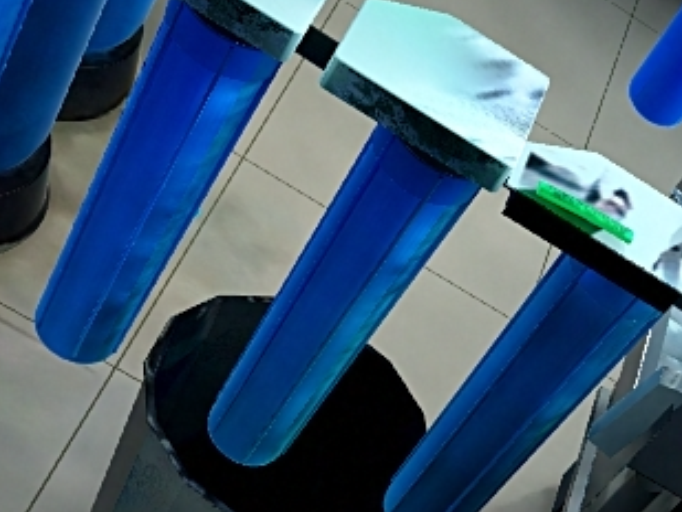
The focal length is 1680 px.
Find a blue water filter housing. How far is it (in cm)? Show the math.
Location: (129, 195)
Opposite edges: (99, 167), (191, 219)
Apparent span = √((191 − 99)² + (219 − 167)²) = 106 px
Actual span ≈ 10.5 cm
Distance = focal length × actual span ÷ apparent span = 1680 × 10.5 ÷ 106 = 166.4 cm
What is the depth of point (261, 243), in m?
3.052
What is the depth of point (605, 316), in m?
1.670
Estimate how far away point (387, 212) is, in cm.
163.4
